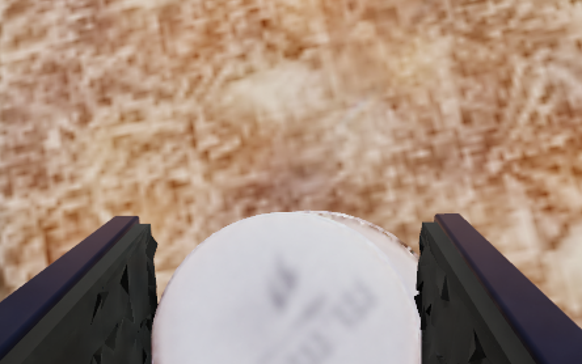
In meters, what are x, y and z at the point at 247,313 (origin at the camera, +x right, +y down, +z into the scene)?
(-0.006, 0.019, 0.091)

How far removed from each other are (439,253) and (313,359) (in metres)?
0.03

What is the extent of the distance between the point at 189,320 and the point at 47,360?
37 mm

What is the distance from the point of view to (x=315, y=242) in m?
0.09

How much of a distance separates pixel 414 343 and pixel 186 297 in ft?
0.11

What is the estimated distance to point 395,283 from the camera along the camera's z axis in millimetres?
91

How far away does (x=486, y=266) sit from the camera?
70mm

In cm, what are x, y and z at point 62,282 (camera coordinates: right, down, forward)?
(-2.4, 1.1, 6.7)

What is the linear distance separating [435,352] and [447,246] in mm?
13

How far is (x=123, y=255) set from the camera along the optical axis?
3.13 inches

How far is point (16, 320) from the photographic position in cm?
5.7

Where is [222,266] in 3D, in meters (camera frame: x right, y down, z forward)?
(-0.010, 0.013, 0.093)

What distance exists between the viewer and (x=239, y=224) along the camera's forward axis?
9.4 cm

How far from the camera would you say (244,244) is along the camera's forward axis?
9.3 cm

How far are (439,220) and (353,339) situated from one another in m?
0.02

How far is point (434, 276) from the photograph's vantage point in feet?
0.26

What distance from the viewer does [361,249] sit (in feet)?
0.30
